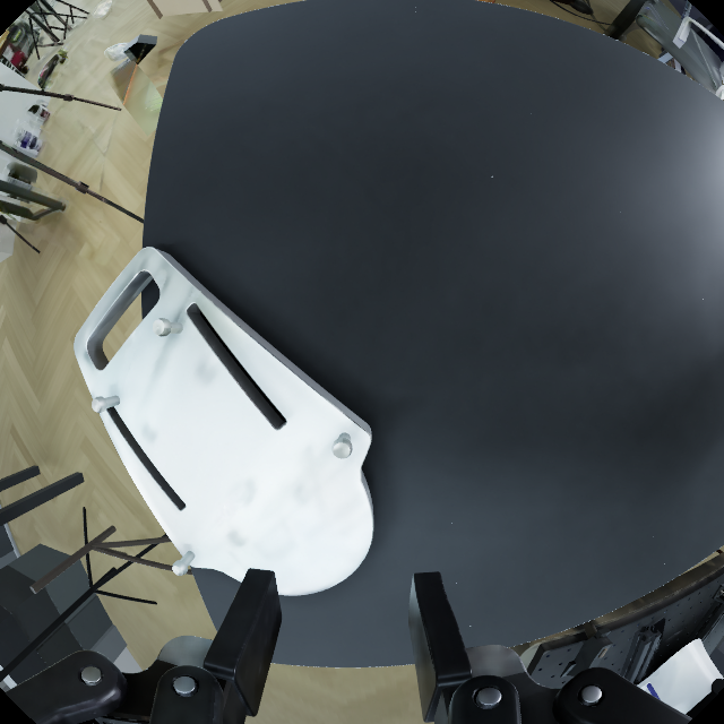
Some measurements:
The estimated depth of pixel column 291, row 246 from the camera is 216 mm.
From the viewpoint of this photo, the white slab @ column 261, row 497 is 206 mm away.
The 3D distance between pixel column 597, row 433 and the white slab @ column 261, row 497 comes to 258 mm.
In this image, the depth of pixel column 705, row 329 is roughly 209 mm.
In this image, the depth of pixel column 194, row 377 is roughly 202 mm.
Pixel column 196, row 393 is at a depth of 202 mm.
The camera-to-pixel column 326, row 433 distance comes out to 202 mm.
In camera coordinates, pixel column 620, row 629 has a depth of 236 mm.
